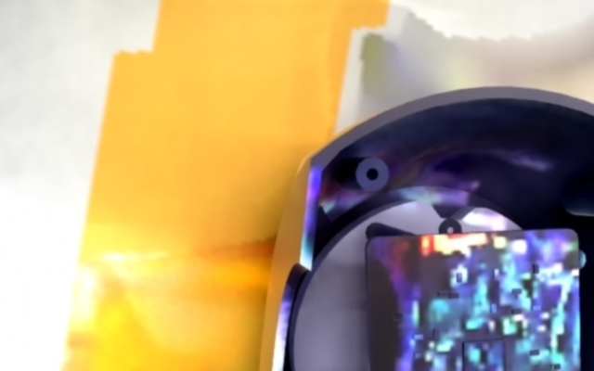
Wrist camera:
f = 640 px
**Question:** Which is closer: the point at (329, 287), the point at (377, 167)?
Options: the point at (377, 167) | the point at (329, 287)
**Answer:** the point at (377, 167)

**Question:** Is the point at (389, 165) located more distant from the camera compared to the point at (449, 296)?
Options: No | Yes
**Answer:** Yes

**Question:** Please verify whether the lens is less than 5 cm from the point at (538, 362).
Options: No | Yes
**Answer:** No

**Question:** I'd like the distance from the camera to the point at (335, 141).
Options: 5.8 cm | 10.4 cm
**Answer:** 10.4 cm

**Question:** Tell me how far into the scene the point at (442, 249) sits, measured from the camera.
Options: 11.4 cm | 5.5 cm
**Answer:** 11.4 cm

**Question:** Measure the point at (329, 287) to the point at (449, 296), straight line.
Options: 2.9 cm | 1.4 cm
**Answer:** 2.9 cm

